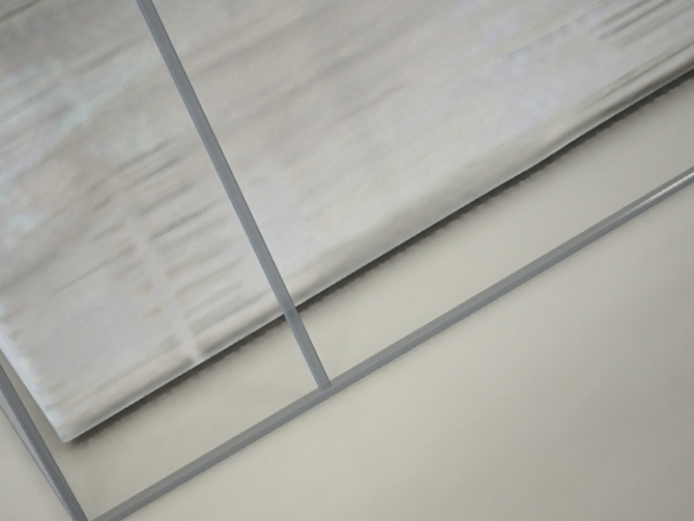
What's the distance to the spot at (594, 461) from the camera position? Answer: 461 mm
How far does the spot at (612, 428) sit from the spot at (404, 207)? Answer: 77 mm
Quick one: depth of the spot at (653, 399)? Answer: 469 mm
At what distance from the camera does the spot at (612, 428) appear? Answer: 466 mm
The spot at (594, 461) and the spot at (423, 436): distance? Answer: 36 mm
How far is the spot at (404, 207) from where the picture was taken? Answer: 521 mm
Could you work out the distance between the spot at (653, 399) and the spot at (416, 216)? Answer: 76 mm
Let me know the depth of the spot at (277, 466). Answer: 489 mm
